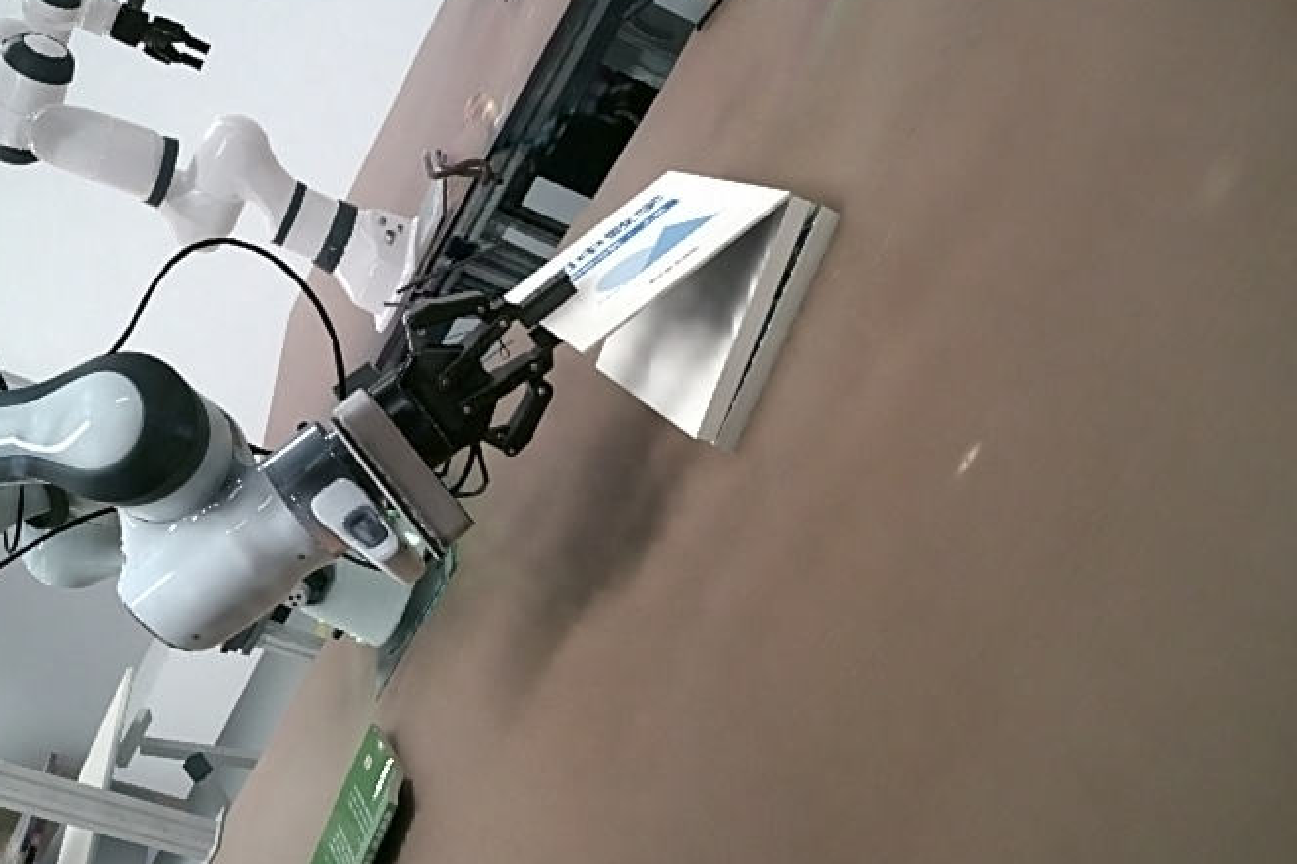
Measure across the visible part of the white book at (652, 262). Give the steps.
True size ≈ 17.3 cm
Edge pixels: (607, 375), (688, 175)
Size in the image = √((688 - 607)² + (375 - 175)²) = 216 px
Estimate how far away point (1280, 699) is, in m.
0.45
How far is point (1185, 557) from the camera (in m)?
0.50
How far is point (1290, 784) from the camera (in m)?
0.43
